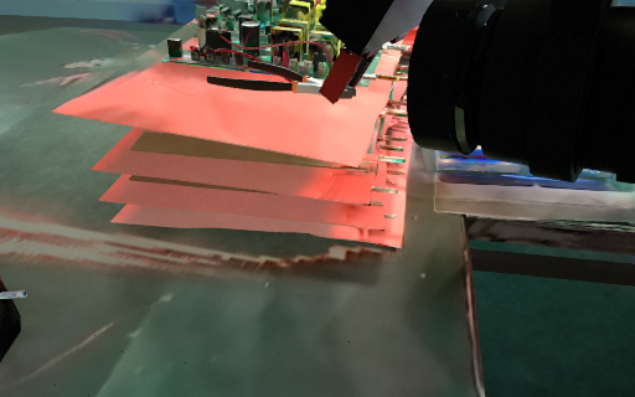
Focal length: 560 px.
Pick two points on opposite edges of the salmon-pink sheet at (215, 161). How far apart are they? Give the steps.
Actual span ≈ 28.9 cm
Opposite edges: (112, 148), (373, 183)
Apparent span = √((373 - 112)² + (183 - 148)²) = 263 px
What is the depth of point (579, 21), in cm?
17.5
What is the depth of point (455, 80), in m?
0.198
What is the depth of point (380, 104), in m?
0.606
